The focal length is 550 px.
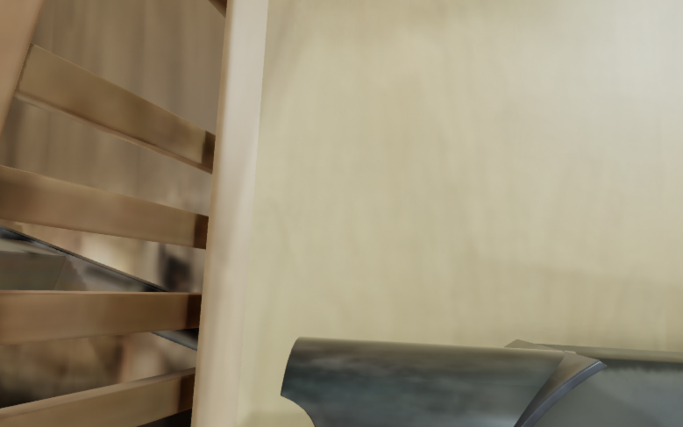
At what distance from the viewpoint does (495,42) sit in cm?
22.0

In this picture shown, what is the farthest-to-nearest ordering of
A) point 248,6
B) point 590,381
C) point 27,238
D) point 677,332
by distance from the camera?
1. point 27,238
2. point 248,6
3. point 677,332
4. point 590,381

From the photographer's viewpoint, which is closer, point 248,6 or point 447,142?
point 447,142

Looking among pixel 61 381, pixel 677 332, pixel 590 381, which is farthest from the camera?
pixel 61 381

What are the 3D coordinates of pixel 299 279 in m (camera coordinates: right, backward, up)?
(-0.017, -0.220, -0.026)

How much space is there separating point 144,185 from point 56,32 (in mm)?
367

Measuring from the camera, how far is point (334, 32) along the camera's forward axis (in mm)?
231

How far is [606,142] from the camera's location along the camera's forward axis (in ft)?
0.685

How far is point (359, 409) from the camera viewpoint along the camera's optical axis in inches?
4.77

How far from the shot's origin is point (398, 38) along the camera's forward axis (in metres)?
0.227

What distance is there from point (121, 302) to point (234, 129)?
99mm

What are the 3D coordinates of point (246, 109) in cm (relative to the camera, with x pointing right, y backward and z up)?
(-4.0, -23.3, 4.4)

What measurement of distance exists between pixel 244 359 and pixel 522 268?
0.372 ft

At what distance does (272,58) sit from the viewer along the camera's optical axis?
23.4 cm

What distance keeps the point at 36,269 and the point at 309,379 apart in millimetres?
873

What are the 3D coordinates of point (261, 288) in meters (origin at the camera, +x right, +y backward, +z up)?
(-0.032, -0.222, -0.030)

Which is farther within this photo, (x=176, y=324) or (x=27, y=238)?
(x=27, y=238)

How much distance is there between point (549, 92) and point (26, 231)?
1079mm

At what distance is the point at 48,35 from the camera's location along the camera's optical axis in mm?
1107

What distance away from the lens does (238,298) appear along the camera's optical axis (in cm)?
22.3

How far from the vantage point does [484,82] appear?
0.718 feet

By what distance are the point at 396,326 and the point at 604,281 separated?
0.261 ft

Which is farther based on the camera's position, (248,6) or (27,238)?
(27,238)
